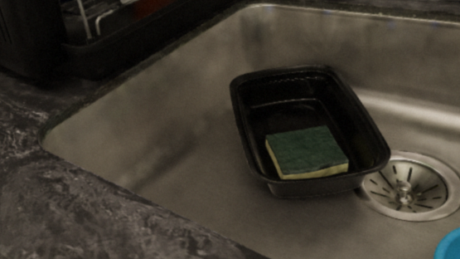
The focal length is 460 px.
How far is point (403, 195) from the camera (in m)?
0.511
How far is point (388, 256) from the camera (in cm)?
42.2
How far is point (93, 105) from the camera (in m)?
0.488
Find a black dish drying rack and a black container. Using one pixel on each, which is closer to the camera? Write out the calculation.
Black dish drying rack: pixel (171, 10), depth ≈ 53.6 cm
Black container: pixel (331, 106), depth ≈ 61.2 cm
Depths: 53.6 < 61.2
Closer: black dish drying rack
